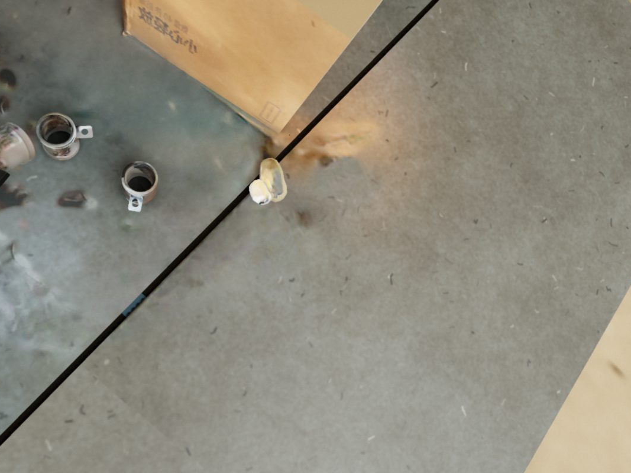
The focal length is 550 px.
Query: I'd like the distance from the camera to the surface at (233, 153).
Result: 101.7 cm
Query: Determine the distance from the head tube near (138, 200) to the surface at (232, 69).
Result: 26.8 cm
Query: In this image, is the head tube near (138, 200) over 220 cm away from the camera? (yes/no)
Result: No
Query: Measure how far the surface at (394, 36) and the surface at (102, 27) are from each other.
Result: 58.6 cm
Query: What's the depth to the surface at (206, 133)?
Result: 100.8 cm
